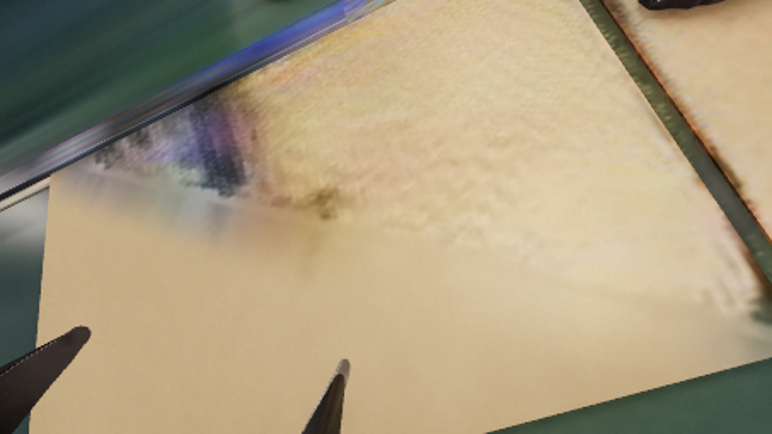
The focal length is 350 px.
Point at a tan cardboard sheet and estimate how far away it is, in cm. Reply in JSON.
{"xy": [486, 165], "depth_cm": 25.5}
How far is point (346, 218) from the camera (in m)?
0.274
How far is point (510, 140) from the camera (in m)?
0.256
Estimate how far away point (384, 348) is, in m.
0.239
